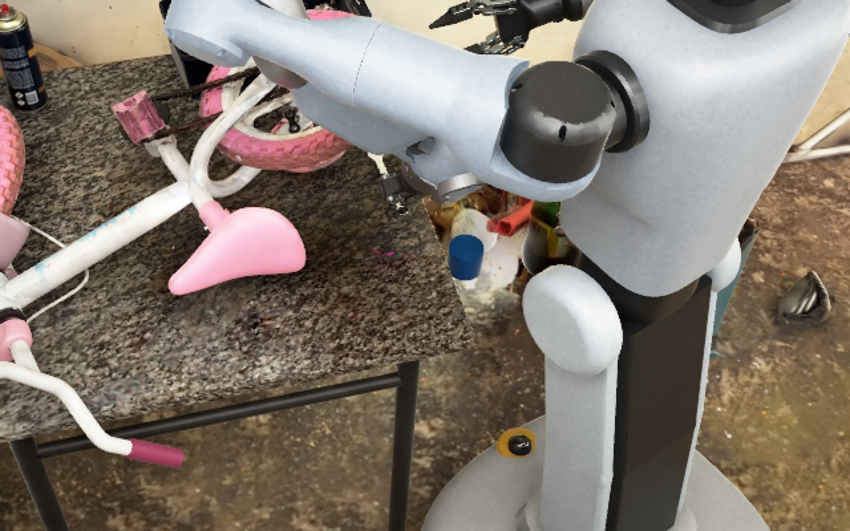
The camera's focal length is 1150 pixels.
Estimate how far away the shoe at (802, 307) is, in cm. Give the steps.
Real span ~ 12.6 cm
Edges: (786, 325), (824, 286)
Span in pixels = sqrt((824 - 786)**2 + (325 - 286)**2) = 54 px
Depth = focal length * real span / span in pixels = 1150 * 12.6 / 54 = 268.3 cm
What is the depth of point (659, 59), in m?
1.07
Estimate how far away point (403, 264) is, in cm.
161.8
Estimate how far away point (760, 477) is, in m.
2.28
